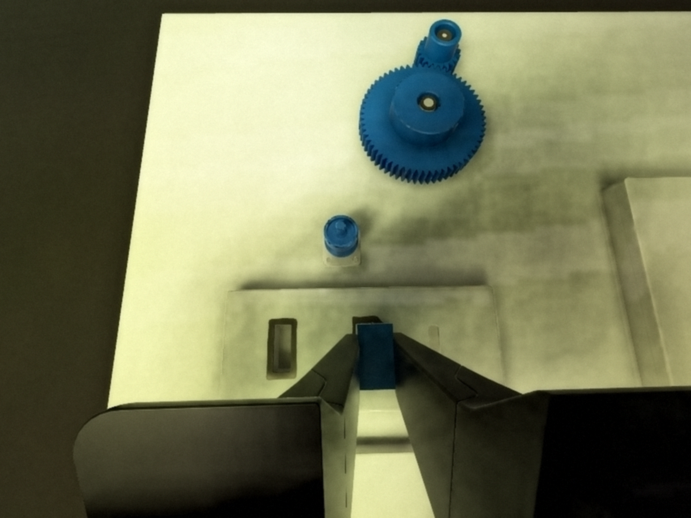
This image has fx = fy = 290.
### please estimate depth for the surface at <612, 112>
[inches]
About 6.2 inches

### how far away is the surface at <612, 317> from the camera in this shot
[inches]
About 5.3 inches

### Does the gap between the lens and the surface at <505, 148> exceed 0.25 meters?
No

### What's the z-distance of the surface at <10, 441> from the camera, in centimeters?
About 13.0 centimeters

